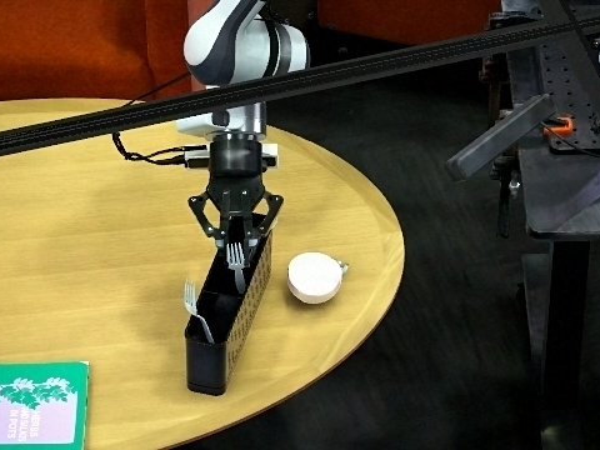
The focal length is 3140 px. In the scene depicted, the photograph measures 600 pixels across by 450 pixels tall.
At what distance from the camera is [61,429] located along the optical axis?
4371 millimetres

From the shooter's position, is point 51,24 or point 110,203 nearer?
point 110,203

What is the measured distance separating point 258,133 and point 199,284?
0.313 meters

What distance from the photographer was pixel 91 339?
450.7cm

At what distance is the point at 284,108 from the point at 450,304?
1.834 ft

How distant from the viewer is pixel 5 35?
16.828 feet

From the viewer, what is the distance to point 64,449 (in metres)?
4.340

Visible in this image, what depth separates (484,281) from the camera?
17.505 ft

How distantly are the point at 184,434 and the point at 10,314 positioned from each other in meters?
0.346

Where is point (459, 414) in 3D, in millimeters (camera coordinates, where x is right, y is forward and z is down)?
(261, 5127, 310)

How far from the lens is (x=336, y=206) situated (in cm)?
468.8

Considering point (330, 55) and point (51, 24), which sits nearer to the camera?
point (51, 24)

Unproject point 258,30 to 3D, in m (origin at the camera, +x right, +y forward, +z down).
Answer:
(-0.057, 4.287, -0.266)

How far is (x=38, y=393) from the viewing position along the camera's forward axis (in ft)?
14.512

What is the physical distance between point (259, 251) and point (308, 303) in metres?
0.105

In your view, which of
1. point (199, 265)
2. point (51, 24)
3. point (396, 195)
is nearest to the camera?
point (199, 265)

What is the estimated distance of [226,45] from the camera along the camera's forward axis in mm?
4242

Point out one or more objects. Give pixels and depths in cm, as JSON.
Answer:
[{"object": "plastic fork", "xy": [238, 276], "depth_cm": 442.3}]
